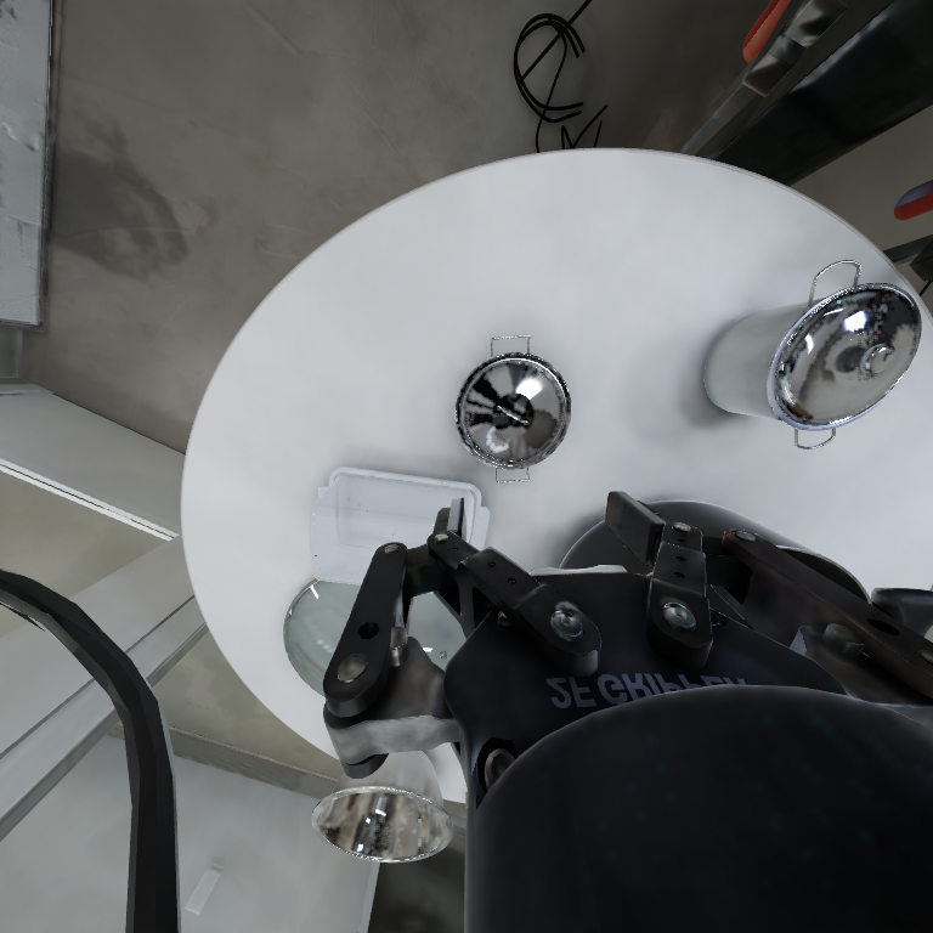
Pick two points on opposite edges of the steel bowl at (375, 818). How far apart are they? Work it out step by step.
True size ≈ 18.8 cm
Edges: (318, 836), (440, 794)
Apparent size = sqrt((440 - 318)^2 + (836 - 794)^2) = 129 px
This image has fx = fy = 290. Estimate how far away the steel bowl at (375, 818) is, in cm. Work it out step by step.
Distance = focal length * true size / apparent size = 290 * 18.8 / 129 = 42.3 cm
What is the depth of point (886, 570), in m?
0.337
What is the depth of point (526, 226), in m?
0.235
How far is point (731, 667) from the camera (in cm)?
6.2
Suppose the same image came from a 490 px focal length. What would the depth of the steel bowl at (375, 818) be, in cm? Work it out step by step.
Distance = focal length * true size / apparent size = 490 * 18.8 / 129 = 71.4 cm
